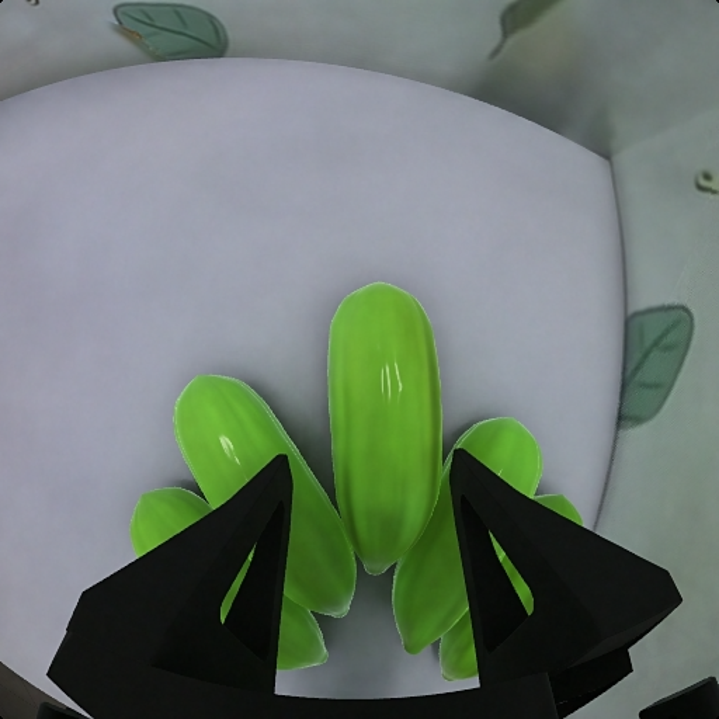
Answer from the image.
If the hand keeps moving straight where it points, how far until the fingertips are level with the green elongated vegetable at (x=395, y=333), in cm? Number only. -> 3.9
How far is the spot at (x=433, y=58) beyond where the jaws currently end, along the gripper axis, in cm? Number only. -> 18.6
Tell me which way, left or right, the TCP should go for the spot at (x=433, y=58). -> right
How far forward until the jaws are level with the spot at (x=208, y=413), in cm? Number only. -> 1.9
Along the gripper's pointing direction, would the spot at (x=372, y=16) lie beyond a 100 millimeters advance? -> Yes.
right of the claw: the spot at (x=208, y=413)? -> No.
